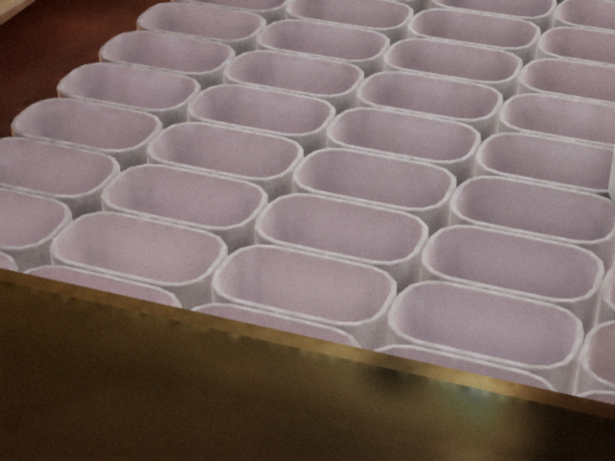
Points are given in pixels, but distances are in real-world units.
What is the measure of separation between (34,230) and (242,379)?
11.4 centimetres

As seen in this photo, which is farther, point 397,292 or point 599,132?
point 599,132

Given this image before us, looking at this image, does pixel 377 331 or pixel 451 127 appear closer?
pixel 377 331

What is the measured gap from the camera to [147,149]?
0.38 metres

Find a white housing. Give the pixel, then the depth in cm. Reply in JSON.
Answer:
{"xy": [170, 104], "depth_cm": 42.9}

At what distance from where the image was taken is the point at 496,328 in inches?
12.70

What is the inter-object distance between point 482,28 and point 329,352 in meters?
0.23

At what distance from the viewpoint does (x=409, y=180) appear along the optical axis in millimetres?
376

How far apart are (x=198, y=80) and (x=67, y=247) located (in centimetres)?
10.1

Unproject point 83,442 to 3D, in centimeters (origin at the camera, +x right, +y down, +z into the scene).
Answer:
(-5.4, 5.1, 30.5)

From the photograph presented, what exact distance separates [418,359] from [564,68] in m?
0.17

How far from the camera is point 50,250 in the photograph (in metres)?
0.34

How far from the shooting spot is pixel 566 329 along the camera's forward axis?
1.026 feet

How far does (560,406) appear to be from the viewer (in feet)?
0.82

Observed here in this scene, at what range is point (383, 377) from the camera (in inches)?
10.32

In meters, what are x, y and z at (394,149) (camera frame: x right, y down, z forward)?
(0.028, -0.026, 0.406)

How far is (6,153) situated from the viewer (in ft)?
1.28

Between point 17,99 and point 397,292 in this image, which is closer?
point 397,292
